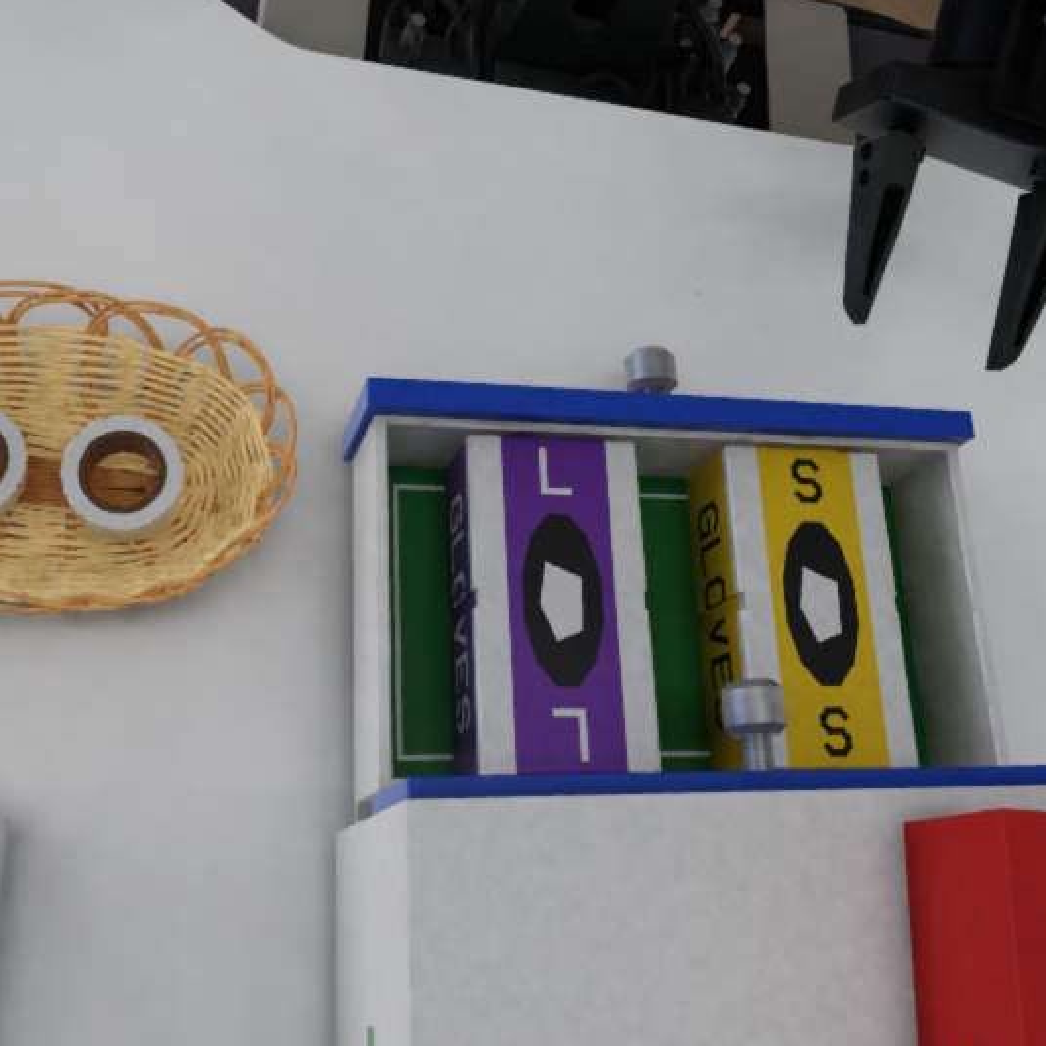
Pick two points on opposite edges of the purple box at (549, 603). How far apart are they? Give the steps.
Real span ~ 7.6 cm
Edge pixels: (448, 607), (644, 601)
Apparent span = sqrt((644 - 448)**2 + (607 - 601)**2) = 196 px
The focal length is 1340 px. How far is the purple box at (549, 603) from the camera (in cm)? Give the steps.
Depth = focal length * real span / apparent span = 1340 * 7.6 / 196 = 52.0 cm
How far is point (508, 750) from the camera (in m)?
0.475
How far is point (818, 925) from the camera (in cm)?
39.6
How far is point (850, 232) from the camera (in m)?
0.525
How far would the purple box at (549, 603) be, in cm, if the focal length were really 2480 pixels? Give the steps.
Depth = focal length * real span / apparent span = 2480 * 7.6 / 196 = 96.2 cm
